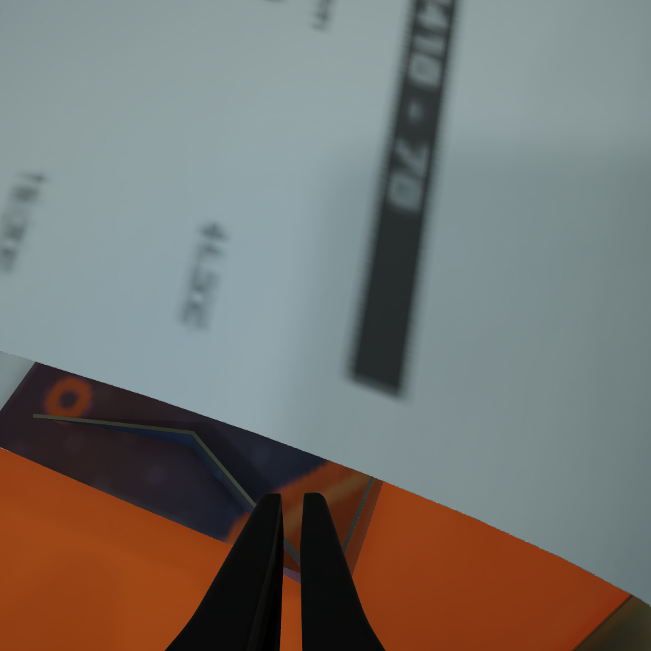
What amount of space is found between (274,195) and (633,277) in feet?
0.12

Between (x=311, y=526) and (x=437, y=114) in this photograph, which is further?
(x=311, y=526)

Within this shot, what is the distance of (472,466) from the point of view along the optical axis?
2.11 inches

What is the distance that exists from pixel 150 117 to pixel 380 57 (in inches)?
0.99

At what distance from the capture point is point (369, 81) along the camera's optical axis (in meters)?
0.07

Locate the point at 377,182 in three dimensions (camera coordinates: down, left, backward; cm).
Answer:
(-1.4, -0.5, -6.1)

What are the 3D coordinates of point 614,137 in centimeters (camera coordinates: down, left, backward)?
(-2.1, -3.2, -6.8)

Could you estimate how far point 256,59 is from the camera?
0.07 metres

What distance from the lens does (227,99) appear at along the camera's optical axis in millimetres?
63

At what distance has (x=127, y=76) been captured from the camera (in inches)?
2.48

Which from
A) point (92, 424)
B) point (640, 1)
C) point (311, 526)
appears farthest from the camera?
point (92, 424)

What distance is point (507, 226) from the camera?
2.42 inches

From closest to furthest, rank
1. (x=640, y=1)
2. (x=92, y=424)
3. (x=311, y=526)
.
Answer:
(x=640, y=1) < (x=311, y=526) < (x=92, y=424)

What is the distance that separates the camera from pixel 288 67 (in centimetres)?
6.5

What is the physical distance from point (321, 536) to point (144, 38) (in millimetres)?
70

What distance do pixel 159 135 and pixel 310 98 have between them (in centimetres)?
1.6

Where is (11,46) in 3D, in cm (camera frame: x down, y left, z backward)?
(-2.9, 3.3, -6.4)

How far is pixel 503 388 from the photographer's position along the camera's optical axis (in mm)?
56

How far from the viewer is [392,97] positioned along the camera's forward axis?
0.212 ft

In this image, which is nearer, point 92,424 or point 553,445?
point 553,445

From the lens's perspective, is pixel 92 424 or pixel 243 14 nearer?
pixel 243 14

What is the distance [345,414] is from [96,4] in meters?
0.05
